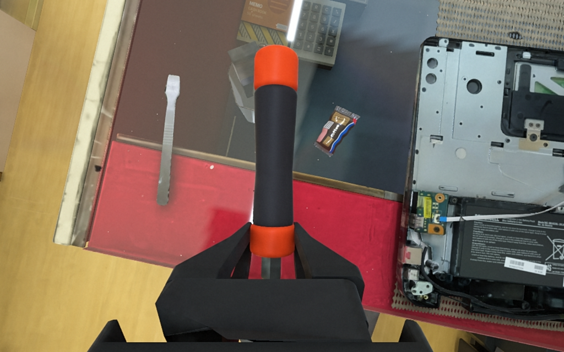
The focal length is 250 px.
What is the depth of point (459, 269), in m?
0.212
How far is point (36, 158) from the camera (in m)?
1.094
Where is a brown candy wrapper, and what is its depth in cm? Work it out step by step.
Pixel: (336, 127)
Edge pixels: (323, 151), (348, 111)
Apparent size = √((348 − 323)² + (151 − 111)²) = 47 px
Real size ≈ 4.5 cm
Depth = focal length × real size / apparent size = 250 × 4.5 / 47 = 23.9 cm
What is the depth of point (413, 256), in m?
0.215
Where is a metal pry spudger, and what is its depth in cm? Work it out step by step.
Pixel: (164, 168)
Edge pixels: (163, 205), (173, 75)
Apparent size = √((173 − 163)² + (205 − 75)²) = 130 px
Real size ≈ 12.1 cm
Depth = focal length × real size / apparent size = 250 × 12.1 / 130 = 23.3 cm
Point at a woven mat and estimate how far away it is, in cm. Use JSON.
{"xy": [542, 37], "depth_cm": 23.3}
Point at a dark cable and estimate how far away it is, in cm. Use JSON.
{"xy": [423, 260], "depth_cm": 21.9}
